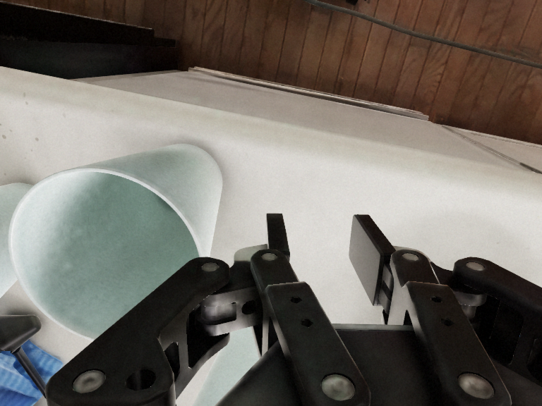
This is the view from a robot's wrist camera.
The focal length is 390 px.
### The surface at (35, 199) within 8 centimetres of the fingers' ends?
No

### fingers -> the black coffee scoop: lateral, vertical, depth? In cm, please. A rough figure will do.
left 23 / down 14 / forward 13

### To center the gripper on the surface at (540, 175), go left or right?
right

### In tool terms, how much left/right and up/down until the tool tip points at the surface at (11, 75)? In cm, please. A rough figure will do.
left 21 / up 6

